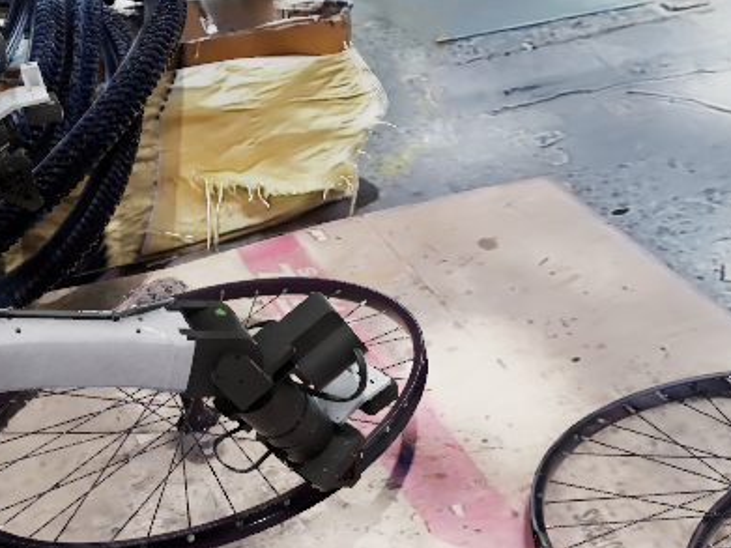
What's the as-the-crow-flies distance from the surface at 498,57 to the bicycle wheel near 281,507? In metres, please. Answer in JSON. Answer: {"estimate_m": 1.61}
Depth-wise, how much farther is the surface at 466,60 than the surface at 28,55? In metres, please. Answer in JSON. Answer: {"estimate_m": 0.88}
what is distance of the bicycle wheel near 281,507 to the camera
In metres, please. Answer in JSON. Answer: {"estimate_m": 1.04}
What is the distance between the surface at 466,60 and the surface at 2,360, measured point to point? In metres, please. Answer in JSON. Answer: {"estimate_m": 1.78}
From the camera, how far is the surface at 365,247? In metres, please. Answer in JSON. Answer: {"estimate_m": 1.75}
Kindly provide the distance between the surface at 365,247 and the surface at 279,96. In metres, please. Answer in JSON. Answer: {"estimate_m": 0.28}
